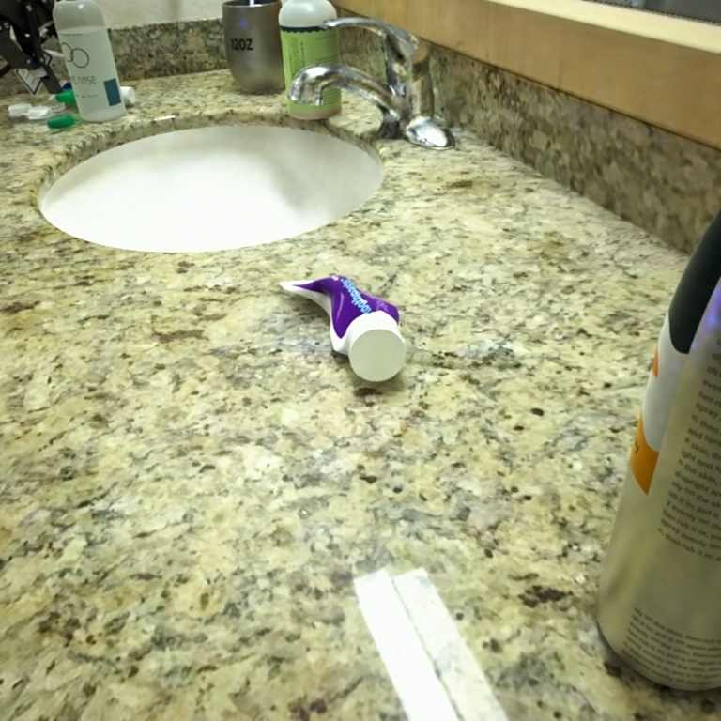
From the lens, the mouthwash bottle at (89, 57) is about 814 mm away.
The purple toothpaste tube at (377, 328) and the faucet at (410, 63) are 454 mm apart.
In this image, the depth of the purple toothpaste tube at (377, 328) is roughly 361 mm.
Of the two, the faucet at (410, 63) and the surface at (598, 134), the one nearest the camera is the surface at (598, 134).
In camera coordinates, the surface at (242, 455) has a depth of 338 mm.
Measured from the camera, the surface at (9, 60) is 820 mm away.
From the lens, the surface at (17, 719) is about 234 mm away.
